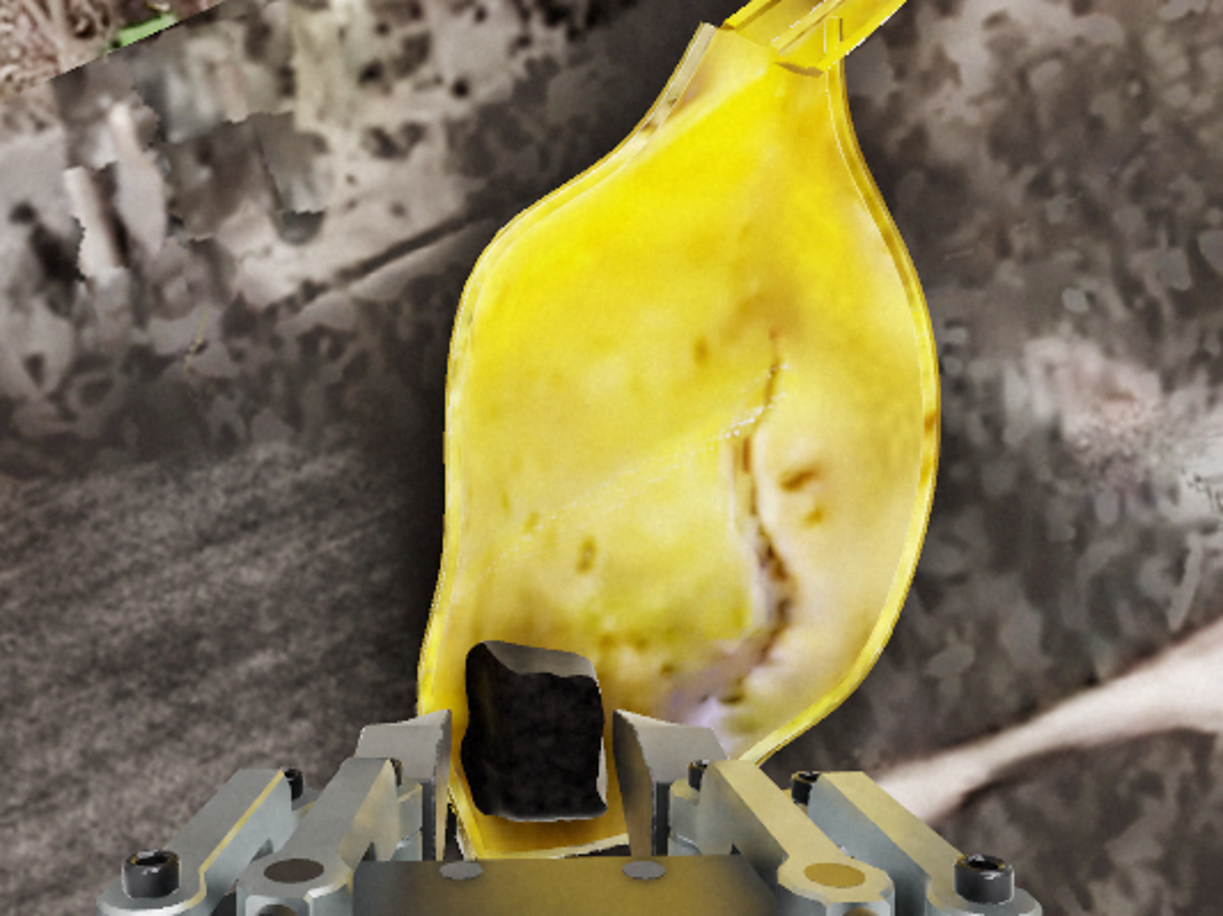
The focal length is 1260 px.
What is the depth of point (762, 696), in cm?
24.0
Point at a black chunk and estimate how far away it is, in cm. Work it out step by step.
Location: (549, 774)
Opposite edges: (533, 647), (533, 821)
Size in pixels = 821 - 647 = 174 px
Actual size ~ 3.2 cm
Depth = focal length * actual size / size in pixels = 1260 * 3.2 / 174 = 23.2 cm
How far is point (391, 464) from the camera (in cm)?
24.6
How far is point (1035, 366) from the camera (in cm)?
24.3
